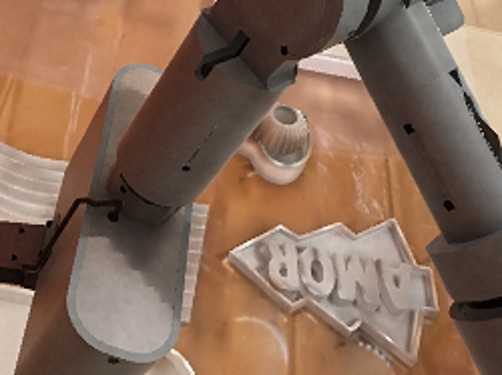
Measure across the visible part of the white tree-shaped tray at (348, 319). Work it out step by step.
Physical size ≈ 15.2 cm
Edge pixels: (266, 232), (439, 309)
Apparent size = sqrt((439 - 266)^2 + (309 - 232)^2) = 189 px
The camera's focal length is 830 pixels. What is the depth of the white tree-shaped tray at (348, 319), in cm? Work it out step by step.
Depth = focal length * physical size / apparent size = 830 * 15.2 / 189 = 66.8 cm
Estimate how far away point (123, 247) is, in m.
0.350
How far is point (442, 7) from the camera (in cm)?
32.3
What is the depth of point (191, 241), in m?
0.694
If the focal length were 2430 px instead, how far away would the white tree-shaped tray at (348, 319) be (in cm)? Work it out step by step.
Depth = focal length * physical size / apparent size = 2430 * 15.2 / 189 = 195.4 cm
